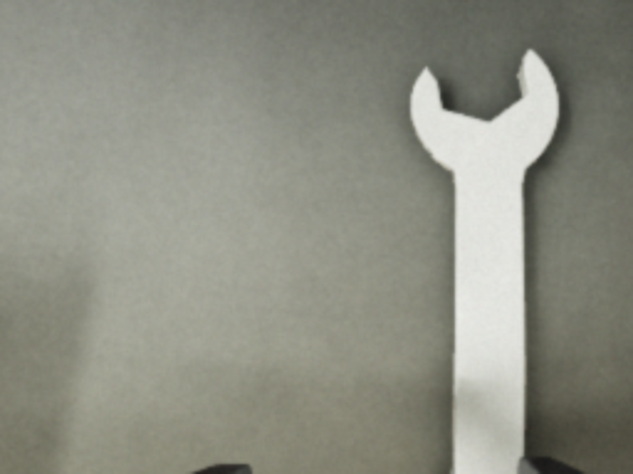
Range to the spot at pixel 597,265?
132 mm.
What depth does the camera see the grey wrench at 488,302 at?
132 mm.
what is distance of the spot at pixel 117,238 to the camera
168 mm.
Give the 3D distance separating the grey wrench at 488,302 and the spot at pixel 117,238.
116 mm.
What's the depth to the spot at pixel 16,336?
177 mm.
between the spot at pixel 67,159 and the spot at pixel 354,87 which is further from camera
The spot at pixel 67,159.
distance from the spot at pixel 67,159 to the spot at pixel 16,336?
57 mm.
